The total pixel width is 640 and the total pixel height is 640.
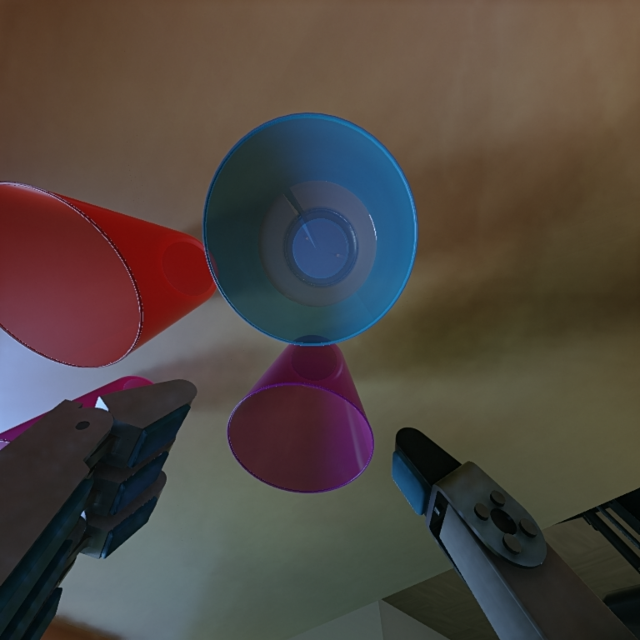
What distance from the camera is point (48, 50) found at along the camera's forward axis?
124 millimetres

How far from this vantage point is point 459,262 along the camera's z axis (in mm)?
150

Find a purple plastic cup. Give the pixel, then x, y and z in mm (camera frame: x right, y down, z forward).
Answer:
[307, 407], at (-10, 75, 172)

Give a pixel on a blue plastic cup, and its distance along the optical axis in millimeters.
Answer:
[347, 238], 110 millimeters

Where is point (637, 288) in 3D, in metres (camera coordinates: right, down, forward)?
(0.236, -0.023, 0.148)

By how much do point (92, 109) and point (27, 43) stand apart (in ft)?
0.145

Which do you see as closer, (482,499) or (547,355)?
(482,499)

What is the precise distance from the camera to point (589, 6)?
0.105 m

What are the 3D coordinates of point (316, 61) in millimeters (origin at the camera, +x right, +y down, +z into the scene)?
(-2, -153, 118)

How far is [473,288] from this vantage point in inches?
6.12

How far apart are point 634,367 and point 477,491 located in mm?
233

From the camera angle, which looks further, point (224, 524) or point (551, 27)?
point (224, 524)

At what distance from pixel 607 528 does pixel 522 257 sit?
191.4cm

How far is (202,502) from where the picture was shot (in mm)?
268

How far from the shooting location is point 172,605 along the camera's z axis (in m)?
0.384

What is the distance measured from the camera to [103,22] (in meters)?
0.118

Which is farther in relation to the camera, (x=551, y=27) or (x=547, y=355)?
(x=547, y=355)

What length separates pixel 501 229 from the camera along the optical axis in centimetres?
14.1

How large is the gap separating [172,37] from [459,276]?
239 mm
